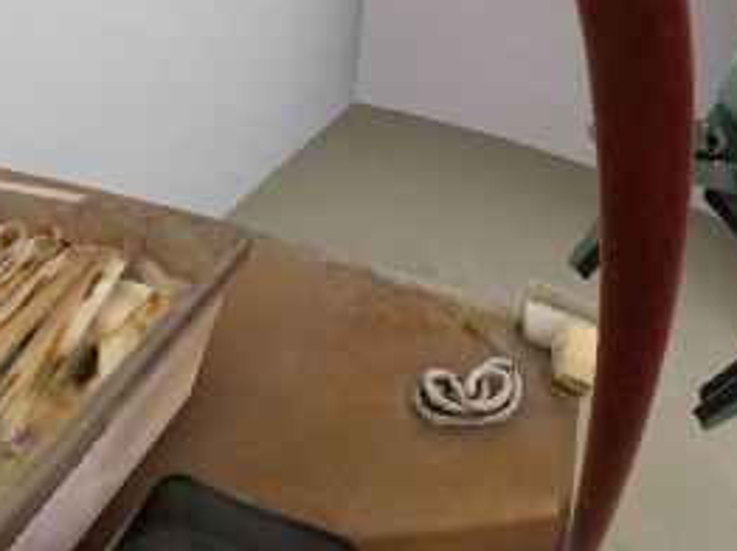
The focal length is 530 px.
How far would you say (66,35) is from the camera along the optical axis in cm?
89.6

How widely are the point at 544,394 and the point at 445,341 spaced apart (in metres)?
0.07

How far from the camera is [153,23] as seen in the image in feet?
3.83

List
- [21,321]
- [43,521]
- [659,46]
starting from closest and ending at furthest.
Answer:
1. [659,46]
2. [43,521]
3. [21,321]

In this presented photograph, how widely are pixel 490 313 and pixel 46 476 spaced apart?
292 mm

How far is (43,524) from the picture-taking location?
0.13 meters

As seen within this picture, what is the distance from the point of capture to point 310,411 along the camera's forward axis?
0.26 metres

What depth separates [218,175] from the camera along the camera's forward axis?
5.763ft

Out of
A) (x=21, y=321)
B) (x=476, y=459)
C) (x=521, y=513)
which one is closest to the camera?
(x=21, y=321)

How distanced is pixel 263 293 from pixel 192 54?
1.31m

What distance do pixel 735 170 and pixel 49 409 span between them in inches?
10.40

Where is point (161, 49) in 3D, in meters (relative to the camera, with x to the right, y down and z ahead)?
(-0.509, -0.611, 1.237)

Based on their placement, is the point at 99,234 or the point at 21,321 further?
the point at 99,234

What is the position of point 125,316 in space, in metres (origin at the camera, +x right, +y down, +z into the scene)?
(-0.101, 0.016, 0.205)

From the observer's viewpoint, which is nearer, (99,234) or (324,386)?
(99,234)

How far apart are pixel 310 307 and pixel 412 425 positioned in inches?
4.04

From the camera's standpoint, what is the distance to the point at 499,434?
269 mm

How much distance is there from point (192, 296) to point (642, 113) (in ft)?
0.51

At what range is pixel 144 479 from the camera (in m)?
0.21

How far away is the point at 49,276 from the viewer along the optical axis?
192 millimetres

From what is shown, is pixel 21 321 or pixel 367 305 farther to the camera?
pixel 367 305

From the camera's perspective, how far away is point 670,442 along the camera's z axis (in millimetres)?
1335

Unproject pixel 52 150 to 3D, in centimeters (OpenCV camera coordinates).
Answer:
(-65.0, -28.4, 95.9)
